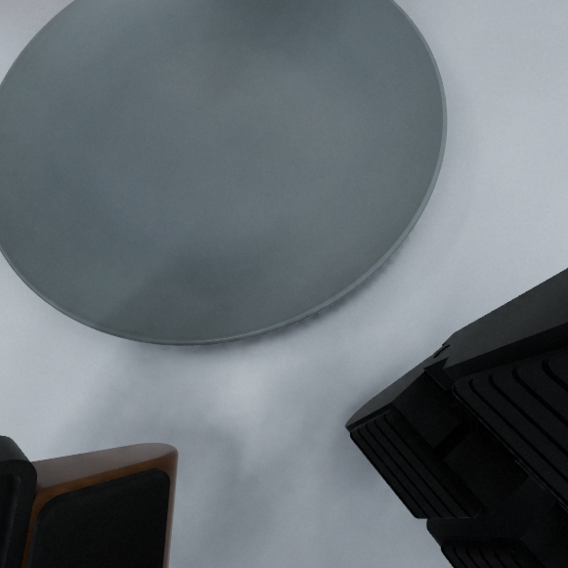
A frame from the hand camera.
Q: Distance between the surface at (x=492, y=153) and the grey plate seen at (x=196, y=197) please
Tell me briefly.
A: 13.5 cm or so.
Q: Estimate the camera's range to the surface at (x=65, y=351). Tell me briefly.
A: Around 12.1 cm.
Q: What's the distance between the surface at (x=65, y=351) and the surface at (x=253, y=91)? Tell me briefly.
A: About 14.7 cm.
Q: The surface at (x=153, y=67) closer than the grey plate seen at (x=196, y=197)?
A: no
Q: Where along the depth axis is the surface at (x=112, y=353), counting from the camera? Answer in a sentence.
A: It's roughly 12.0 cm from the lens.
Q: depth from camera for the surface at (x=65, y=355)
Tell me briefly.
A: Approximately 12.1 cm.
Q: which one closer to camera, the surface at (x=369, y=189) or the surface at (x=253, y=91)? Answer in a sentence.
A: That would be the surface at (x=369, y=189).
